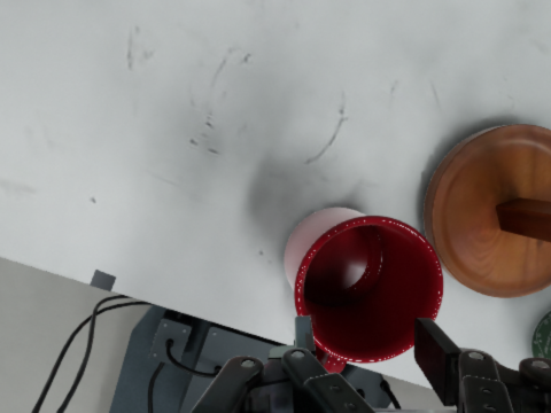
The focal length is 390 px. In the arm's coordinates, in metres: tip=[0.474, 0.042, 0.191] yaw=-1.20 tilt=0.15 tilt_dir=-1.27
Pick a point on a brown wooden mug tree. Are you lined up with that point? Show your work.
Brown wooden mug tree: at (496, 238)
Where the gripper would land: (304, 259)
Error right in the picture ≈ 0.163 m
Error up in the picture ≈ 0.014 m
Picture right, in the arm's axes = (cos(yaw), sin(yaw)) = (cos(-1.20), sin(-1.20)) = (0.362, -0.932)
Picture up, in the arm's axes = (-sin(yaw), cos(yaw)) = (0.932, 0.362)
Move = error right × picture right + error up × picture up = 0.163 × (0.362, -0.932) + 0.014 × (0.932, 0.362) = (0.072, -0.147) m
Target = tip + move = (0.474, 0.042) + (0.072, -0.147) = (0.546, -0.105) m
Distance to move = √(0.072² + (-0.147)²) = 0.164 m
Lined up (within 0.02 m)? 0.164 ≥ 0.02, so no
